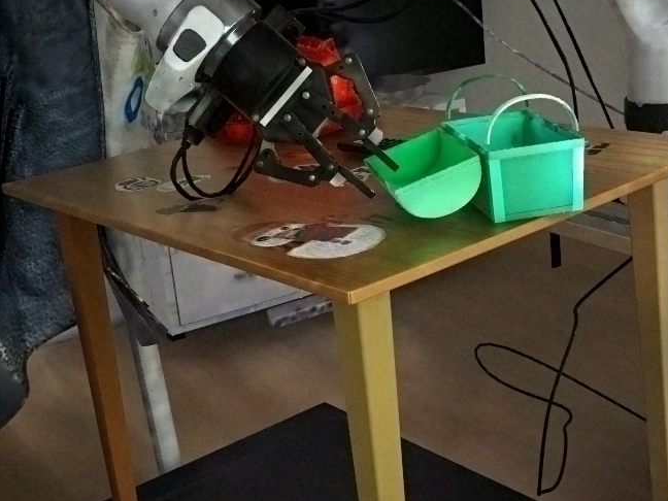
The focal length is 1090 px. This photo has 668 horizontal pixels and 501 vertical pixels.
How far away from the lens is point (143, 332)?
1.46 meters

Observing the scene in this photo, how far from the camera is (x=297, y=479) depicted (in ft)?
5.13

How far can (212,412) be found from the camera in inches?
109.43

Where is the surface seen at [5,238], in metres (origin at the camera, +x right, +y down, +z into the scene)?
(-0.419, -0.015, 1.386)

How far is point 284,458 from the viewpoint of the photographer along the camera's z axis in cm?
162.9

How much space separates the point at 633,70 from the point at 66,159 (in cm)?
74.8

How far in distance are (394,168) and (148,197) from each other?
0.940ft

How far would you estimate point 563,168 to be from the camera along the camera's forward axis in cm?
89.0

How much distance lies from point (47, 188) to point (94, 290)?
0.13 metres

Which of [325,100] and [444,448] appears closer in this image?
[325,100]

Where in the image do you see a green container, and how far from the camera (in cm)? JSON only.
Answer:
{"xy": [476, 161], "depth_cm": 88.1}

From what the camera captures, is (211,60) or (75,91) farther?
(75,91)

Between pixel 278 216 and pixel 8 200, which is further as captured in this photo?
pixel 8 200

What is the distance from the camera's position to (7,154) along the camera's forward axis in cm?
136.7

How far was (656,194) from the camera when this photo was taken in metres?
1.07

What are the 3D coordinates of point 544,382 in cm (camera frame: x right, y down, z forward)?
(53.4, 33.6, 276.0)

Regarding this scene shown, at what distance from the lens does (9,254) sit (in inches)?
54.75

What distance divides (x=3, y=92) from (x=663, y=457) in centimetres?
88.8
